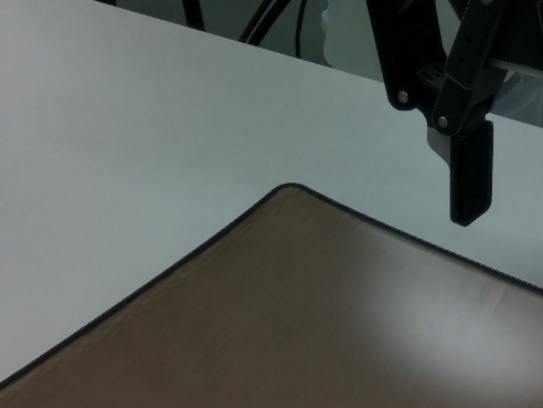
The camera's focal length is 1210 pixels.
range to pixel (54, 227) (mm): 586
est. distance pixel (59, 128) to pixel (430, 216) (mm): 219
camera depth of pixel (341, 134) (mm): 653
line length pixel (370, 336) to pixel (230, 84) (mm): 296
